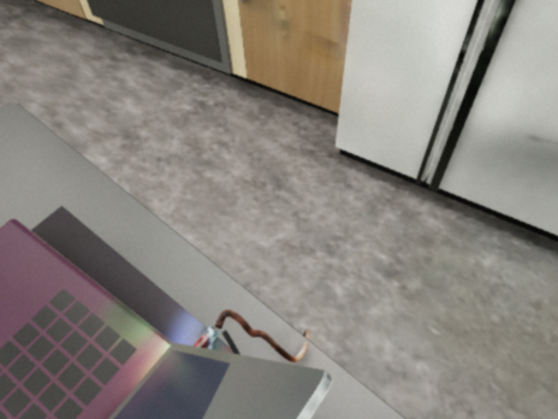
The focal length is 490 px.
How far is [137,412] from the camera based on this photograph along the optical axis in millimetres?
326

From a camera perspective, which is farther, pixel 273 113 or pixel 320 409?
pixel 273 113

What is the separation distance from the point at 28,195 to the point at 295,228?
105.9cm

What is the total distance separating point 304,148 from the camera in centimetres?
182.8

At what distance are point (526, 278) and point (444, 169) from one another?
0.415 metres

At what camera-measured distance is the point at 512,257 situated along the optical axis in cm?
154.4

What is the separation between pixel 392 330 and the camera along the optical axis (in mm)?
1427

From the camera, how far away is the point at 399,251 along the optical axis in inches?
61.86

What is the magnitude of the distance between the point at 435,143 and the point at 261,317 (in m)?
1.066

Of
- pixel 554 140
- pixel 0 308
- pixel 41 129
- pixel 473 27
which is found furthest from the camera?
pixel 554 140

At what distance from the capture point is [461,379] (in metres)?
1.344

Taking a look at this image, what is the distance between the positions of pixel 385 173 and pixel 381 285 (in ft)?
1.433

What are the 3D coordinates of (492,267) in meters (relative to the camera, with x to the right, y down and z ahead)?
(0.658, 0.179, 1.526)

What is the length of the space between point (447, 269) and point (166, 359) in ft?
4.289

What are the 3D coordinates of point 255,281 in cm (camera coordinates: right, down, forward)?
(-7.3, 22.3, 153.1)

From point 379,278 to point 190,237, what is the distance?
62.5cm

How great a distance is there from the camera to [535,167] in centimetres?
132.8

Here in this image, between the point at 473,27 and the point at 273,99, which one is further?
the point at 273,99

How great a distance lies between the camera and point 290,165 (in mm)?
1785

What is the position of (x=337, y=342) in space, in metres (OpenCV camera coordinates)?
(0.167, 0.380, 1.413)

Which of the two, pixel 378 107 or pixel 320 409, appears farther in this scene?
pixel 378 107

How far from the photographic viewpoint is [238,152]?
72.07 inches

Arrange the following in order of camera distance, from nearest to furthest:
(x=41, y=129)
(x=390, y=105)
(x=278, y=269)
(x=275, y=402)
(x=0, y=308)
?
(x=275, y=402)
(x=0, y=308)
(x=41, y=129)
(x=390, y=105)
(x=278, y=269)
